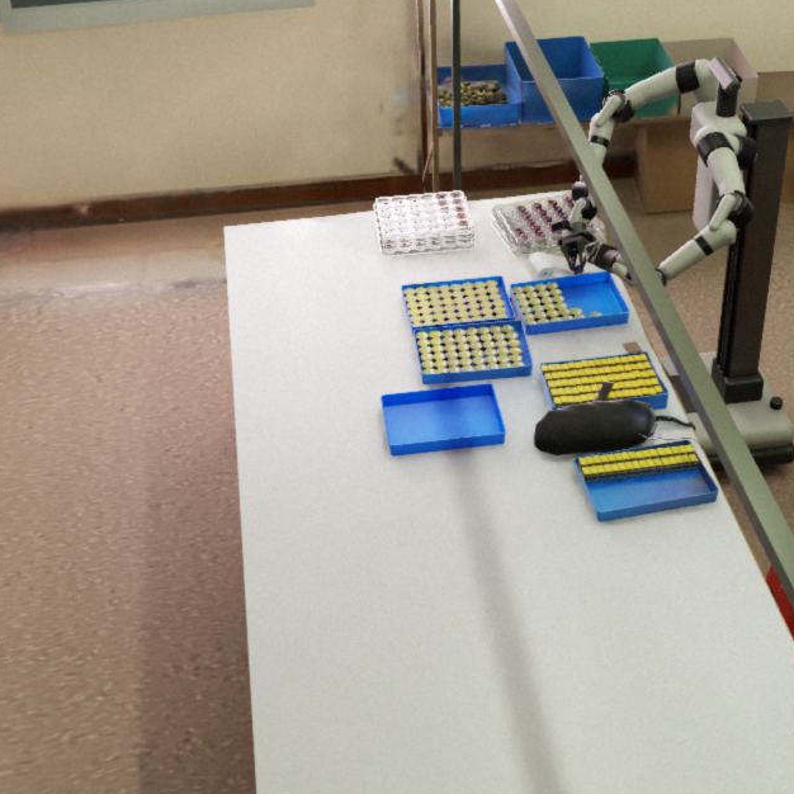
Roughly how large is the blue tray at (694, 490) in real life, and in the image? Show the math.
Actual span ~ 33.0 cm
Edge pixels: (583, 490), (706, 469)
Apparent span = sqrt((706 - 583)**2 + (490 - 469)**2) = 125 px
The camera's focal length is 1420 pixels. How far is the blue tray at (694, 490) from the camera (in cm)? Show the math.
Distance from the camera = focal length * actual span / apparent span = 1420 * 33.0 / 125 = 374.9 cm
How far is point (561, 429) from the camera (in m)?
3.639
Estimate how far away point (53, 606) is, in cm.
428.9
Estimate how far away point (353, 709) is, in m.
3.017
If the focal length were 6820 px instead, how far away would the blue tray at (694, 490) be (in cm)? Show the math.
Distance from the camera = focal length * actual span / apparent span = 6820 * 33.0 / 125 = 1800.5 cm
